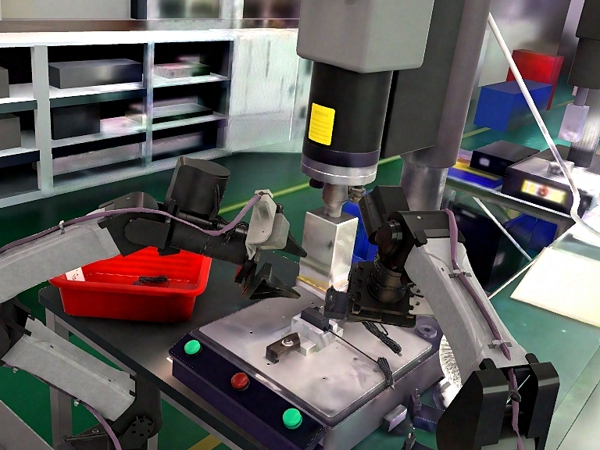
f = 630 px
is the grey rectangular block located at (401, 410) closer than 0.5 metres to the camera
no

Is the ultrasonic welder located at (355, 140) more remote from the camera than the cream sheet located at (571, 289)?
no

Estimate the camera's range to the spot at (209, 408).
approx. 1.19 metres

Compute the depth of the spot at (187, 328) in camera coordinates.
approx. 1.43 metres

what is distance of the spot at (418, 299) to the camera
approx. 0.91 metres

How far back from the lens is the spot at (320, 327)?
approx. 1.24 metres

